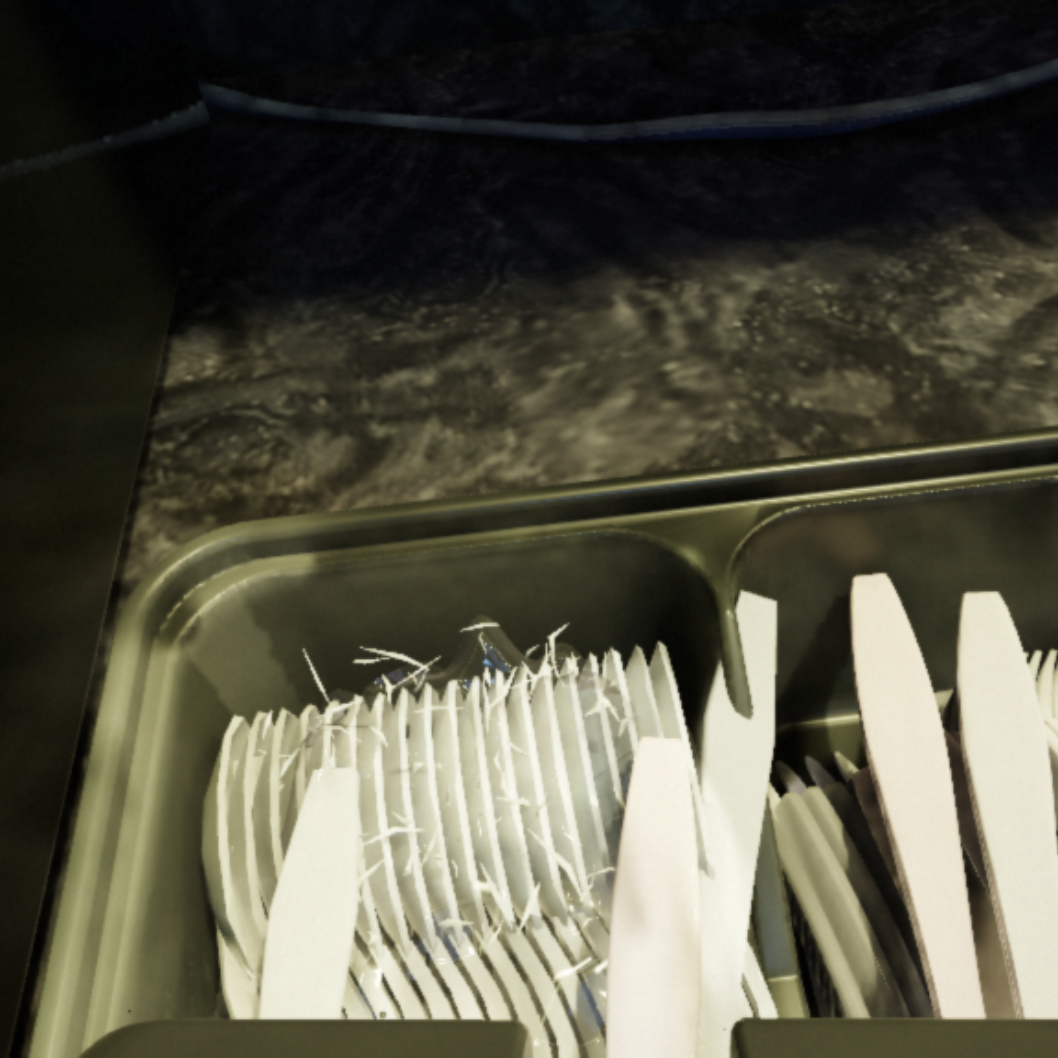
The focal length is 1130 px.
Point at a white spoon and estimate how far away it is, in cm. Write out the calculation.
Position in the image: (320, 858)
Opposite edges: (273, 893), (357, 903)
Span in pixels = √((357 − 273)² + (903 − 893)²) = 85 px
Physical span ≈ 1.4 cm
Depth = focal length × physical span / span in pixels = 1130 × 1.4 / 85 = 18.6 cm
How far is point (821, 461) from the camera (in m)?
0.226
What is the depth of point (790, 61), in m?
0.486
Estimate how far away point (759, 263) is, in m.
0.391
